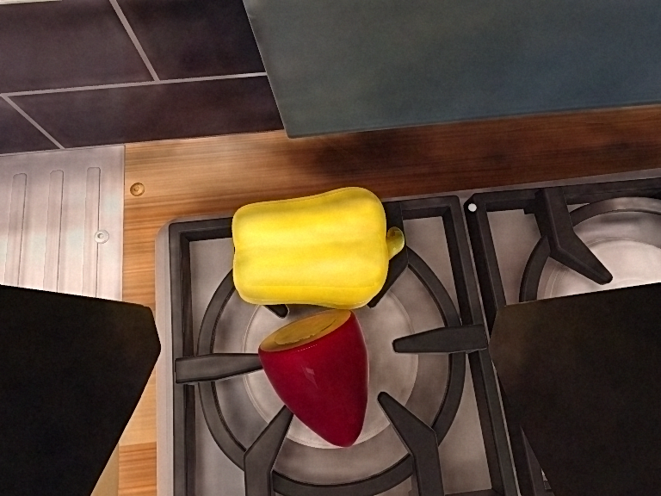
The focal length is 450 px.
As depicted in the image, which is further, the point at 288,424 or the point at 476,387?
the point at 476,387

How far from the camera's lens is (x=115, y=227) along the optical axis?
9.00 inches

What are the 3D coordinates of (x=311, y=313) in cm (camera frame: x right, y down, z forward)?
(-0.8, 2.9, 20.0)

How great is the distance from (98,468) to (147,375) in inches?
0.78

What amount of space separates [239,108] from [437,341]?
0.467 ft

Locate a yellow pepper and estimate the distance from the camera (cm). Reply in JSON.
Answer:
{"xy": [350, 244], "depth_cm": 15.5}

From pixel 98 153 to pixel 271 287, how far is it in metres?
0.146

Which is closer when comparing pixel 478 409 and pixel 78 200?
pixel 478 409

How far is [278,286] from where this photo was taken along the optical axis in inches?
6.11

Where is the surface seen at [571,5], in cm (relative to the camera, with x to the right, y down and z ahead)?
(7.0, -7.1, 13.2)

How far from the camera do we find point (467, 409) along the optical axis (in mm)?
197

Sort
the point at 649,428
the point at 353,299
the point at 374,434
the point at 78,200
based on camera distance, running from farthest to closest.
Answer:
the point at 78,200
the point at 374,434
the point at 353,299
the point at 649,428

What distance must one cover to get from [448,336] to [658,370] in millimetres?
140

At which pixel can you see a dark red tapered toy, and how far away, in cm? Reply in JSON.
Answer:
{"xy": [320, 349], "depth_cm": 15.5}

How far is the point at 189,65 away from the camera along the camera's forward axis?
18.8cm

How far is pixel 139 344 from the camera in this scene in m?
0.085

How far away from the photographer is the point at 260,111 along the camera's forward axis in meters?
0.226

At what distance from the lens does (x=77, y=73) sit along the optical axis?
0.186 metres

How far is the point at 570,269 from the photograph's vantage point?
8.20 inches
